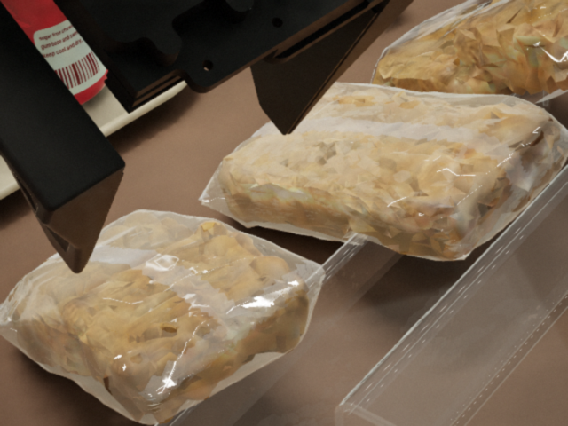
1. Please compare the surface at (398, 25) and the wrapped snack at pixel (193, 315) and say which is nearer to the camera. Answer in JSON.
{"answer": "wrapped snack at pixel (193, 315)"}
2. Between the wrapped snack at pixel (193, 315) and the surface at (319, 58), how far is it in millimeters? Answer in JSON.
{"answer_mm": 85}
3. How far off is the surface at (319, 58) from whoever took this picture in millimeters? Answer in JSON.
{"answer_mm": 390}
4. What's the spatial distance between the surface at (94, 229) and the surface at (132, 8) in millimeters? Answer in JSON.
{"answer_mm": 68}
